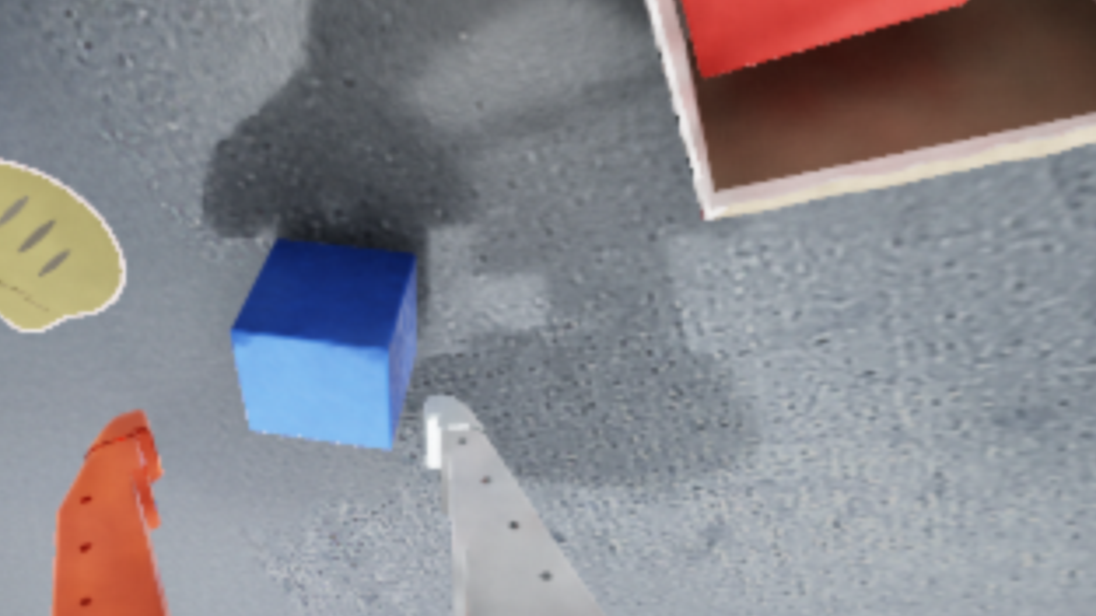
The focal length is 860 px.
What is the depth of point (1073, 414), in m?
0.174
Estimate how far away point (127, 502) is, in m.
0.129
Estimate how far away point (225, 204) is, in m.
0.176
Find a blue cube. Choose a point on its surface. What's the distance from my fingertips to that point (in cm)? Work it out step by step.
Where the fingertips would meet: pixel (352, 411), depth: about 15.7 cm
Blue cube: pixel (327, 348), depth: about 15.6 cm
Ahead = object depth - fingertip depth = 15.6 - 15.7 = -0.1 cm
Right of the fingertips: about -0.5 cm
Down from the fingertips: about -1.1 cm
Straight-line distance = sqrt(ahead^2 + right^2 + down^2) = sqrt((-0.1)^2 + (-0.5)^2 + (-1.1)^2) = 1.2 cm
